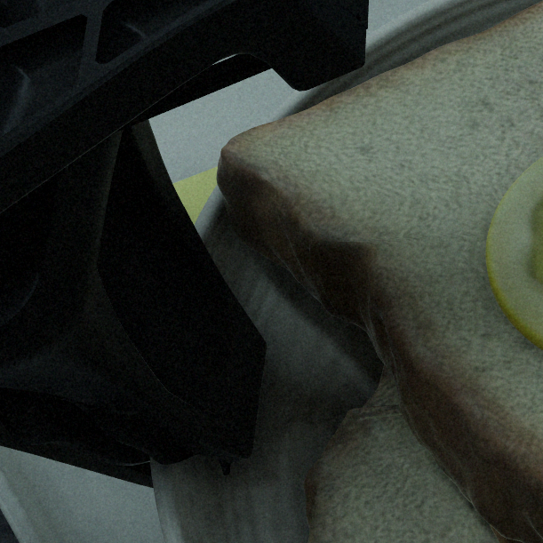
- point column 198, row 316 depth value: 12.9 in
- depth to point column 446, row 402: 11.7 in
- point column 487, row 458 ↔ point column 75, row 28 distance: 3.3 in
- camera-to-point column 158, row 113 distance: 10.7 in
